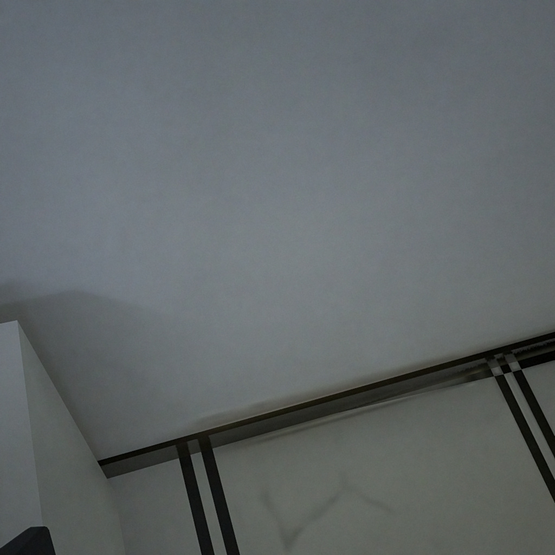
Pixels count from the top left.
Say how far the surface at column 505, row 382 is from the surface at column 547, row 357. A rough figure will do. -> 11 centimetres
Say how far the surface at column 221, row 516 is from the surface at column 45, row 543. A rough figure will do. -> 100 centimetres
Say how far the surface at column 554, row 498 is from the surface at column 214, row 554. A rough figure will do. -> 58 centimetres
